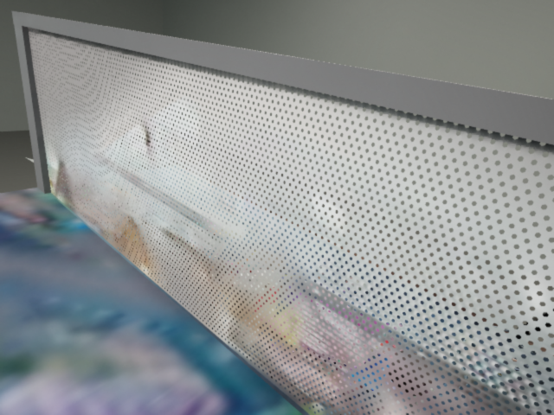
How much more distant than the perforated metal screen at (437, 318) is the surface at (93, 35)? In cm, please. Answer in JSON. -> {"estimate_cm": 35.0}
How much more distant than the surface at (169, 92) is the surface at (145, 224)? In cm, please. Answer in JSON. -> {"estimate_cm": 18.9}
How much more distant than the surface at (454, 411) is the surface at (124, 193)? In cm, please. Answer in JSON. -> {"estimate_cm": 45.3}
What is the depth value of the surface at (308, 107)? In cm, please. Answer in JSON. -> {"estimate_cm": 47.3}
